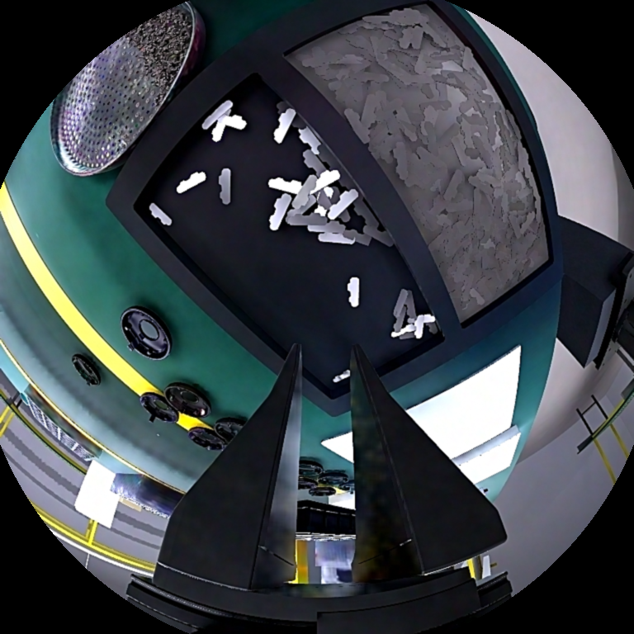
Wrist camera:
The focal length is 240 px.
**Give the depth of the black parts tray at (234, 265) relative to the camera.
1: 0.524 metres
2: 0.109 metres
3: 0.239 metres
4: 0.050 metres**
2

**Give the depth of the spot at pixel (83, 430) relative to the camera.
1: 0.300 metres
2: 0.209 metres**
1

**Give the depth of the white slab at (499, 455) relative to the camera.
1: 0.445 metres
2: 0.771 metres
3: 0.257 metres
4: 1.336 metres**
3

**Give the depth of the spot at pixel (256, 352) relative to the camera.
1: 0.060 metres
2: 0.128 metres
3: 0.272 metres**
2

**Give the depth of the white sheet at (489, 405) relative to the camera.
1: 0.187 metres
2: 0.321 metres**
1

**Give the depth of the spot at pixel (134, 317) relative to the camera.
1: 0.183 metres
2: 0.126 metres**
2

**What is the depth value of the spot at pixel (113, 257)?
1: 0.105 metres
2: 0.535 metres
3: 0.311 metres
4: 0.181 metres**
1

